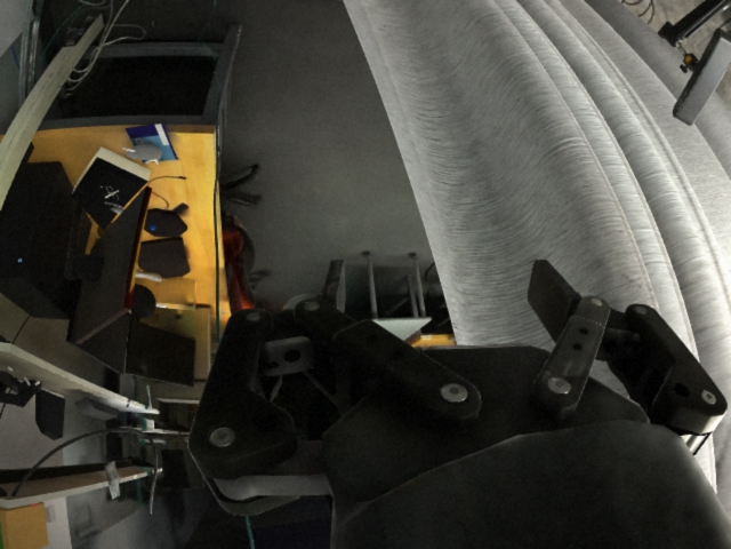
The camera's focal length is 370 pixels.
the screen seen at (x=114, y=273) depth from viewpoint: 88.3 centimeters
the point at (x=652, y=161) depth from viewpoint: 29.1 centimeters
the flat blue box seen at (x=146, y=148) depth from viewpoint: 103.5 centimeters
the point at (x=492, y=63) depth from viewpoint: 31.0 centimeters
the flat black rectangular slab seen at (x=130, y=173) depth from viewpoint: 108.8 centimeters
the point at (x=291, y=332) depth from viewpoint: 11.4 centimeters
